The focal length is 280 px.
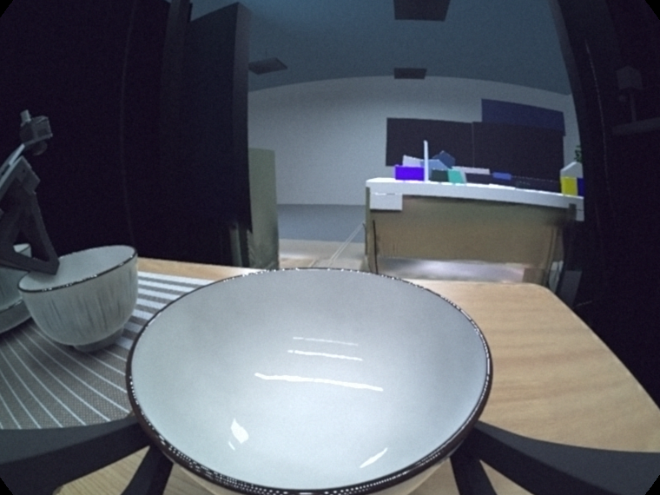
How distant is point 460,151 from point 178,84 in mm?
1707

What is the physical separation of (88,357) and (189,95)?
164.6cm

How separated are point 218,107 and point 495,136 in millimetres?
1657

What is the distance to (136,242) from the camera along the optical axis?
4.228 ft

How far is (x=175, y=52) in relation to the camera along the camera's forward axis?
105.3 cm

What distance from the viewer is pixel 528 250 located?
1255 millimetres

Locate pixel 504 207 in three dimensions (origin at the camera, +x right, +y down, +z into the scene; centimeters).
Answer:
(92.2, -20.8, 124.7)

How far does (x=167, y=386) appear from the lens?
0.250 feet

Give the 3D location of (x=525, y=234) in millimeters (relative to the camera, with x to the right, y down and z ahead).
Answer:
(1062, -73, 1240)

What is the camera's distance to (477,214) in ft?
4.280

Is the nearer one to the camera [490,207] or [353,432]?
[353,432]

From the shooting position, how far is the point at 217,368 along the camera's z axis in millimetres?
109

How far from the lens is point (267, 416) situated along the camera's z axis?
102 millimetres

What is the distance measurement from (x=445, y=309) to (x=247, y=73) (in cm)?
168.0

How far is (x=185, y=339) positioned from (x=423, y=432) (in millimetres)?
99

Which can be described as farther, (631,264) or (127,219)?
(127,219)

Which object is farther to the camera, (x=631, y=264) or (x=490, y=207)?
(x=490, y=207)

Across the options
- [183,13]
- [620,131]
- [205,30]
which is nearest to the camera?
[620,131]

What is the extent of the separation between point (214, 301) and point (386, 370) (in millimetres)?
86

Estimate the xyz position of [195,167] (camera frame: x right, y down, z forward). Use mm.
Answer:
(-771, -462, 1417)

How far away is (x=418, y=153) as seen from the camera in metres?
1.633

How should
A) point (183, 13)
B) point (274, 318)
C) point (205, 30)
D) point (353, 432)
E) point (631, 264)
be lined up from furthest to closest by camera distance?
point (205, 30), point (183, 13), point (631, 264), point (274, 318), point (353, 432)

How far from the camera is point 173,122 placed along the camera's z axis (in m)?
1.171
